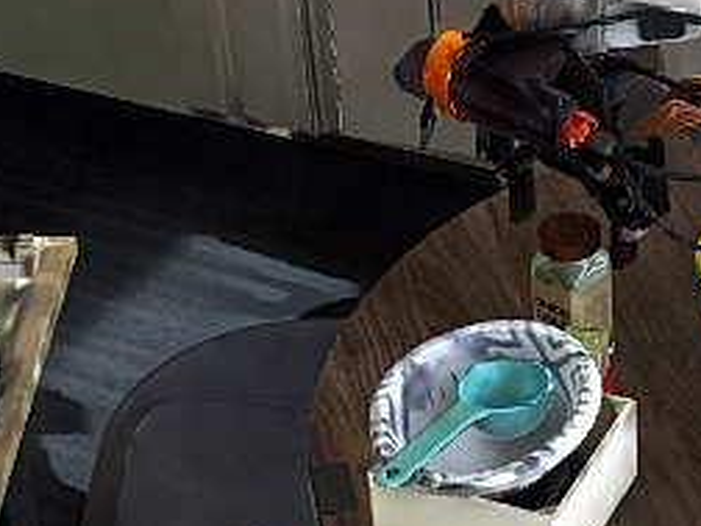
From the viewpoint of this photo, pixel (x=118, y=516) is 2.5 m away.
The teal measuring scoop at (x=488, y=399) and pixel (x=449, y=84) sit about 0.2 m from each other.
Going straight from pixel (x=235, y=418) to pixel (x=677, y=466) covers 1.2 m.
